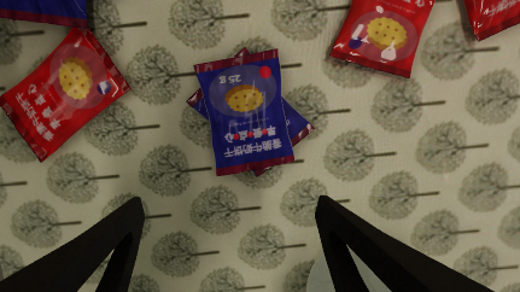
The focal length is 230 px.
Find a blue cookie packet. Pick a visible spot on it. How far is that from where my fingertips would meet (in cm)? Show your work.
Where the fingertips would meet: pixel (230, 206), depth ≈ 11.0 cm
Blue cookie packet: pixel (257, 142), depth ≈ 19.2 cm
Ahead = object depth − fingertip depth = 19.2 − 11.0 = 8.2 cm
Right of the fingertips ≈ 2.4 cm
Down from the fingertips ≈ -2.7 cm
Total distance = √(ahead² + right² + down²) = √(8.2² + 2.4² + (-2.7)²) = 9.0 cm
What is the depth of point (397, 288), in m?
0.061
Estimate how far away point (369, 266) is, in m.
0.072
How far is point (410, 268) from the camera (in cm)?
5.8
